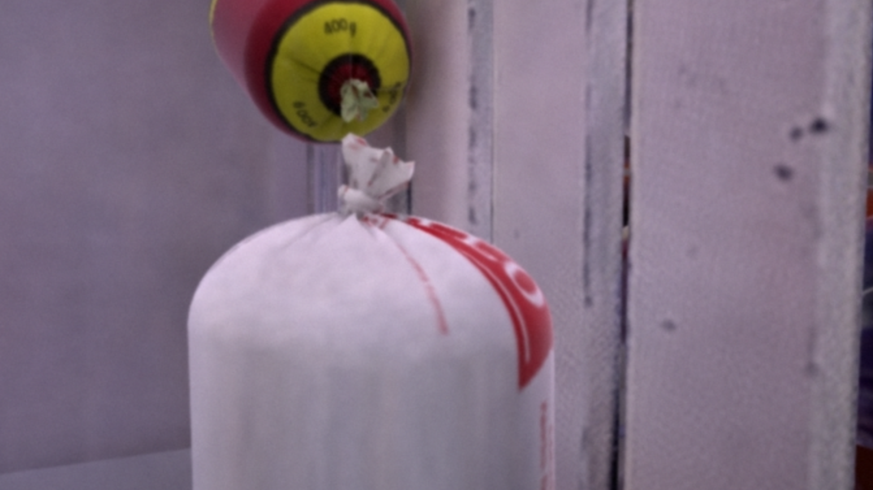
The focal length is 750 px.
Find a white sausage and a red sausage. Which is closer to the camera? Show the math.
White sausage: at (444, 446), depth ≈ 10.2 cm
Red sausage: at (340, 73), depth ≈ 24.9 cm
Compare the depths: 10.2 < 24.9
Closer: white sausage
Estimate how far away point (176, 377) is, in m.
0.515
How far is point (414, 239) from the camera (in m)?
0.113
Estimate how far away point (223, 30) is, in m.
0.298
